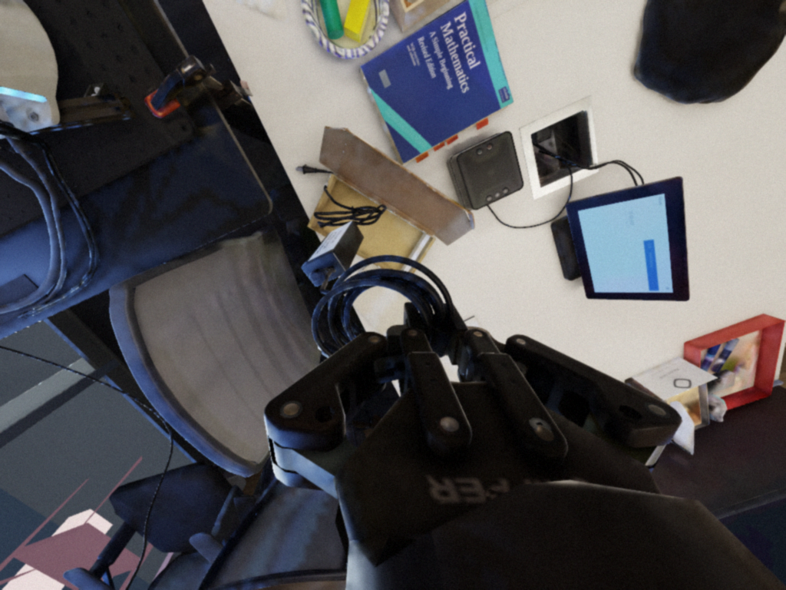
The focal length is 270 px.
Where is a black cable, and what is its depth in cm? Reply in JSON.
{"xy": [380, 212], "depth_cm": 47.7}
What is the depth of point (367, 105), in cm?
54.8
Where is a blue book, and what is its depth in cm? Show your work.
Pixel: (463, 51)
Opposite edges: (378, 115), (498, 50)
Span in pixels = √((498 - 378)² + (115 - 50)²) = 136 px
Real span ≈ 25.1 cm
Distance = focal length · real span / span in pixels = 270 · 25.1 / 136 = 49.8 cm
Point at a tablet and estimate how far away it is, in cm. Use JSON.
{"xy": [648, 250], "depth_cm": 54.4}
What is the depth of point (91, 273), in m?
0.477
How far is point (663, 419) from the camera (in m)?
0.082
